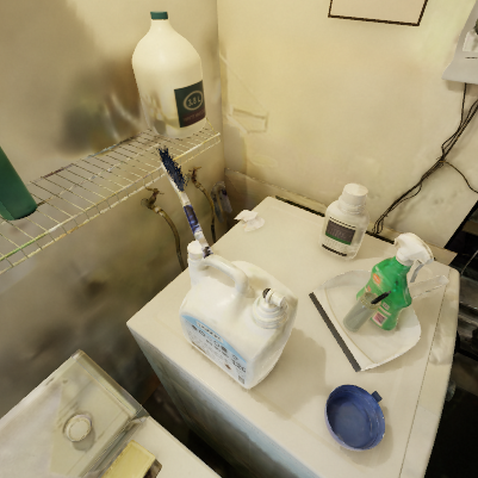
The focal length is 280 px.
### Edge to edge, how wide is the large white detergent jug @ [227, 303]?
Approx. 0.227 m

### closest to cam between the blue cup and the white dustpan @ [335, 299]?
The blue cup

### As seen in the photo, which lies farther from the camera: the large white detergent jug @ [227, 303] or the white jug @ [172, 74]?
The white jug

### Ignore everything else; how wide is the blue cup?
Approx. 0.115 m

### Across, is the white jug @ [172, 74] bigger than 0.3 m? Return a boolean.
False

